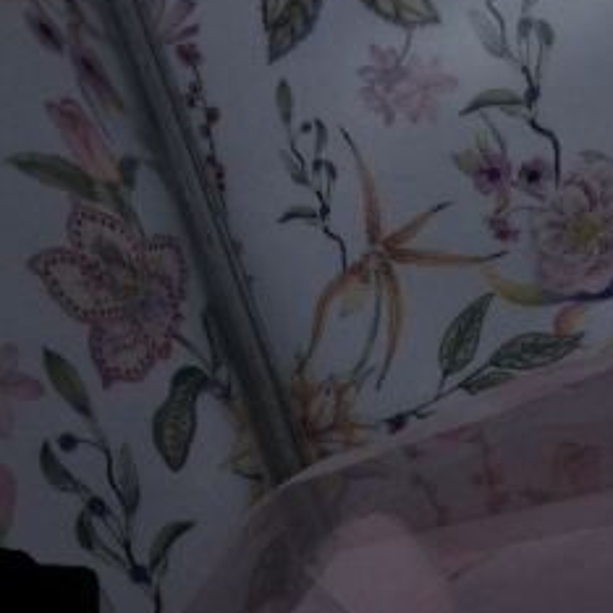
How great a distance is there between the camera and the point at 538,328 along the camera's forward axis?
1.550ft

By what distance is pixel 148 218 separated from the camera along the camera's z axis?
545 millimetres

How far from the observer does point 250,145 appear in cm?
59.0

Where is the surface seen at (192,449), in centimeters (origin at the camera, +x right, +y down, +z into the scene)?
(-8.9, 13.1, 47.9)

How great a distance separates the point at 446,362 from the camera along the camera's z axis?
510 mm

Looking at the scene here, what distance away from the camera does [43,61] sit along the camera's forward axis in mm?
513

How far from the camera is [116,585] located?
370 mm

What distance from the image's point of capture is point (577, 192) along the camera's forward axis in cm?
46.0

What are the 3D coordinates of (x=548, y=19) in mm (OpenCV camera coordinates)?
(224, -248, 472)

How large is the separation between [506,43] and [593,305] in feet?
0.82

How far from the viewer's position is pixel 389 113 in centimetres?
53.3

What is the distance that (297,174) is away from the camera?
572 millimetres

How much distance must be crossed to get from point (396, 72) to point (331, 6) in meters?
0.09

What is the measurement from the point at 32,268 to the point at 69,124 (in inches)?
5.81

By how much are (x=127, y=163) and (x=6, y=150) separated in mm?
116

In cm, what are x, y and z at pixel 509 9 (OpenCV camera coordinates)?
(19.2, -26.0, 48.6)

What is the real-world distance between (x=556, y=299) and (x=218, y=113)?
0.39 meters
